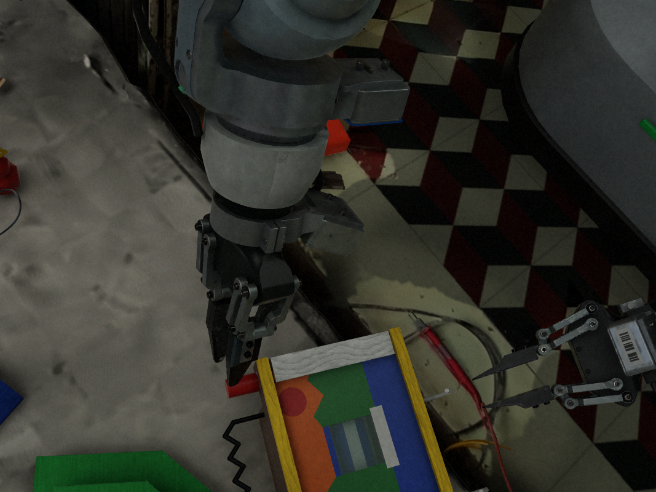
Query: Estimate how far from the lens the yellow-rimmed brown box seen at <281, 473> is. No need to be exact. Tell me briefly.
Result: About 54 cm from the camera.
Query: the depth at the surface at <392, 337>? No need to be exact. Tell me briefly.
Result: I'd say 60 cm.
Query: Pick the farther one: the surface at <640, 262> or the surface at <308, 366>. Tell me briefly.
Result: Farther: the surface at <640, 262>
